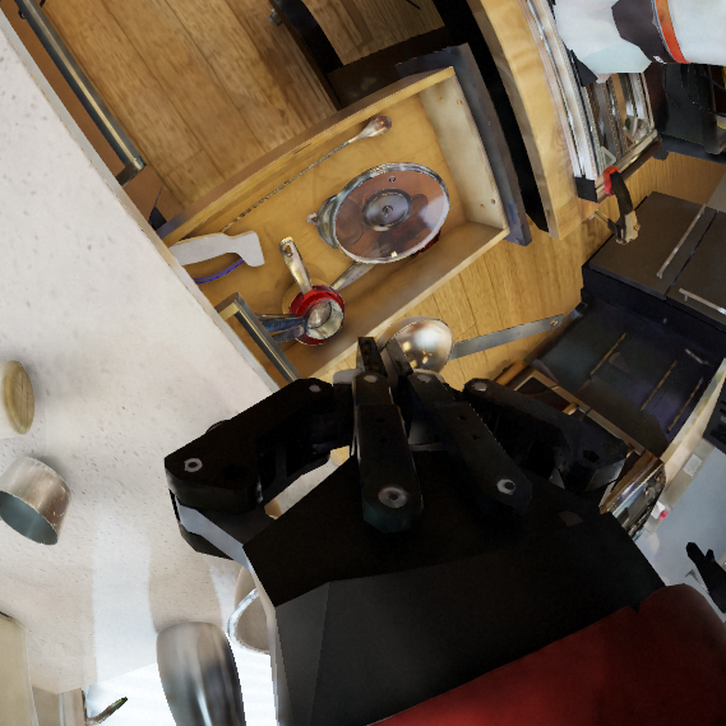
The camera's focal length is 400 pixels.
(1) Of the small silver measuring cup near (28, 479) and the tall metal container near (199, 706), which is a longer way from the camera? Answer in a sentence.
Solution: I'd go with the tall metal container.
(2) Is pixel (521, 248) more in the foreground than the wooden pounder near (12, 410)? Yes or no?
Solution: no
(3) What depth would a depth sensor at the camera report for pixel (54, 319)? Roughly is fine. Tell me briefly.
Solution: 16 centimeters, roughly.
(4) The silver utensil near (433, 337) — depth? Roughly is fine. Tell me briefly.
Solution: Around 18 centimeters.
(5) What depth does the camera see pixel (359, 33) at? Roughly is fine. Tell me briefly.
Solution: Maybe 88 centimeters.
